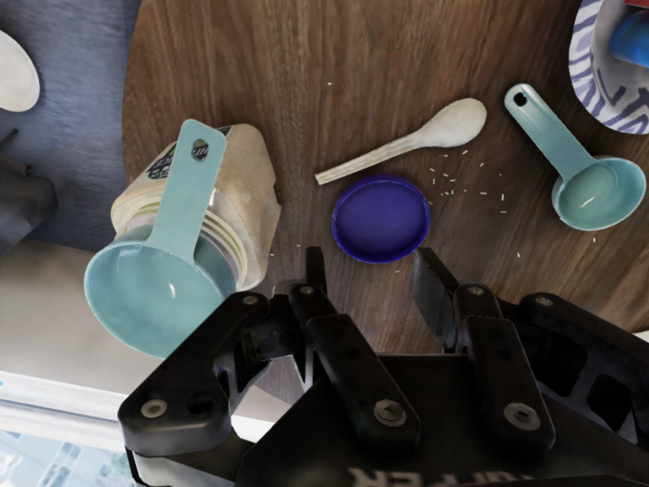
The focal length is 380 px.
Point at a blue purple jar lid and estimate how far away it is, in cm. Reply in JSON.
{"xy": [366, 213], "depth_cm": 38.0}
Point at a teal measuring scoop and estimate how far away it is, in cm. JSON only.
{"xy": [608, 179], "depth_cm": 33.1}
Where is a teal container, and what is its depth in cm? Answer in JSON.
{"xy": [136, 305], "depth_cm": 27.4}
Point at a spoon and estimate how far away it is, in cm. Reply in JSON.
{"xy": [443, 130], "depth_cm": 31.5}
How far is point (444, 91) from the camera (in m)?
0.308
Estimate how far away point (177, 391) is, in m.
0.085
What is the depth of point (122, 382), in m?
1.030
